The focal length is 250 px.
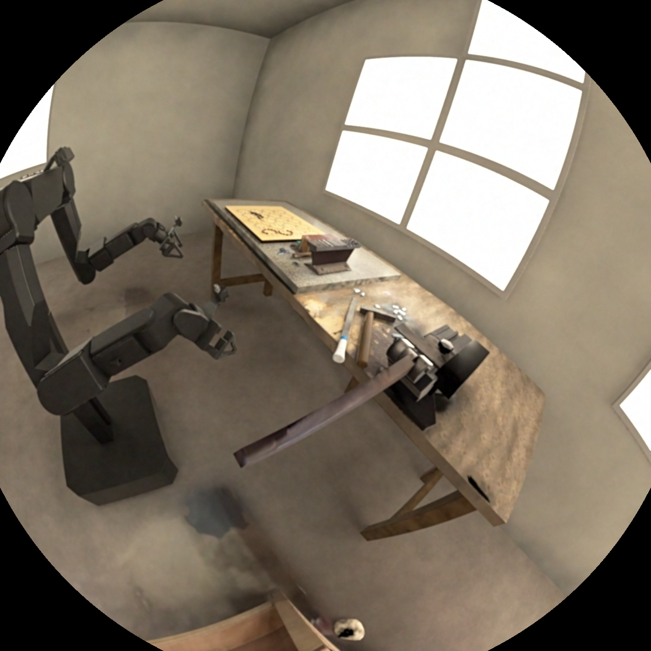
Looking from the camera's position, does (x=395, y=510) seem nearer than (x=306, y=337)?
Yes

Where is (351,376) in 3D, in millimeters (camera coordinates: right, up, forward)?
(200, -399, 1922)

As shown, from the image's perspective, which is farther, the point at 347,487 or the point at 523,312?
the point at 347,487

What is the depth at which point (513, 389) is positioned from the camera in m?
0.747

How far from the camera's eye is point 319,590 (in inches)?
28.24

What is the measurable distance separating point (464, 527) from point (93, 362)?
1955mm

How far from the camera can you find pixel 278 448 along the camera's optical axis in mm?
333

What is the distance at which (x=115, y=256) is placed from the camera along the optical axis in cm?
68.2

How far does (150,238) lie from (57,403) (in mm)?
683

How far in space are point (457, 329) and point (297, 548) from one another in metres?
1.295

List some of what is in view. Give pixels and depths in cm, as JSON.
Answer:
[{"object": "grey grooved anvil", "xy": [322, 255], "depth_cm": 92.9}, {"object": "grey flat file", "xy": [347, 324], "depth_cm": 76.9}, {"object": "hammer", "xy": [363, 339], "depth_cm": 70.1}, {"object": "black machine", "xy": [458, 360], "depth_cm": 56.7}, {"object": "pale patterned board", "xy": [278, 217], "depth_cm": 136.7}]

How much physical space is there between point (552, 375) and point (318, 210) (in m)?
1.950

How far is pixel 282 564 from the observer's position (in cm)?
79.7

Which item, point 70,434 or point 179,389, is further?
point 179,389

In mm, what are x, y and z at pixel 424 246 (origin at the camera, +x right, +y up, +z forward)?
(553, 440, 1272)

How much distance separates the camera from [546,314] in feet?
2.701

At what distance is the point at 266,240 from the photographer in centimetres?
104.6

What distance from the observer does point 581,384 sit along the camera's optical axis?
704mm
